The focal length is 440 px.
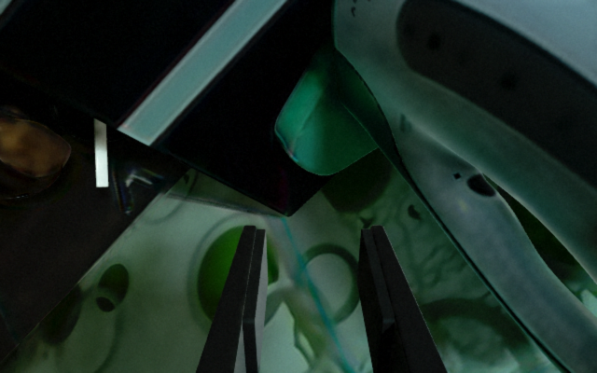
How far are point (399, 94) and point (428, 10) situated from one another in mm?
46

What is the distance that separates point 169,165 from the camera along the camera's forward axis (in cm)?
43.3

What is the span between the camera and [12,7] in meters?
0.177

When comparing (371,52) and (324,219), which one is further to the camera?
(324,219)

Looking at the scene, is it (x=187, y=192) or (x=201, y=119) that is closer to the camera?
(x=201, y=119)

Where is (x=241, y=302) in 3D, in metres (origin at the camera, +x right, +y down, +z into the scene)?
(-0.014, 0.029, 0.109)

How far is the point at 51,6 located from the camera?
183 mm

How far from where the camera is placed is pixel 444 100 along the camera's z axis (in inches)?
6.66

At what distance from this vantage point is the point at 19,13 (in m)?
0.179

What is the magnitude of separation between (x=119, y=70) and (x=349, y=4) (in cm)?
11.6

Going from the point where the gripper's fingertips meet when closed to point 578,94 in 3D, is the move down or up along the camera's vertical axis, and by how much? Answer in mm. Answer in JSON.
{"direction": "up", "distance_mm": 48}

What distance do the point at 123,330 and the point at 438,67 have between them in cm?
40.9

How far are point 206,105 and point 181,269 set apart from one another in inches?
8.89

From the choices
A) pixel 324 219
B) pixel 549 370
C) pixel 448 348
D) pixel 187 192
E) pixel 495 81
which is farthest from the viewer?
pixel 187 192

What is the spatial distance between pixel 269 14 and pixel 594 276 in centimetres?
18.9

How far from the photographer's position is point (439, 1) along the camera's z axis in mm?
155

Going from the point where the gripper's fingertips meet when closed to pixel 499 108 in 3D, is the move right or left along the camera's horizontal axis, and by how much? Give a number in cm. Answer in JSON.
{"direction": "right", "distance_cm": 6.2}

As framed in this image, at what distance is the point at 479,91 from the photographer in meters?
0.150

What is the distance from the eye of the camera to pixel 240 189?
12.57 inches

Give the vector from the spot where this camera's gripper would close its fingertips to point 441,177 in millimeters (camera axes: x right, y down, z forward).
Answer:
(71, -28, 87)

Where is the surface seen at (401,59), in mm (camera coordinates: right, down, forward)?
(43, -53, 183)

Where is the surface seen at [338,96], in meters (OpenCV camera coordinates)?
(0.024, -0.055, 0.268)

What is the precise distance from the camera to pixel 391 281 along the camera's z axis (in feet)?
0.381

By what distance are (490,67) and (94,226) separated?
16.01 inches

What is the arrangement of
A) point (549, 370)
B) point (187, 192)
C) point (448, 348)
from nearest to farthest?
point (549, 370)
point (448, 348)
point (187, 192)

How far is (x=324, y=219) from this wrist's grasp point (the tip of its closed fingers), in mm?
219

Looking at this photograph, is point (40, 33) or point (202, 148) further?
point (202, 148)
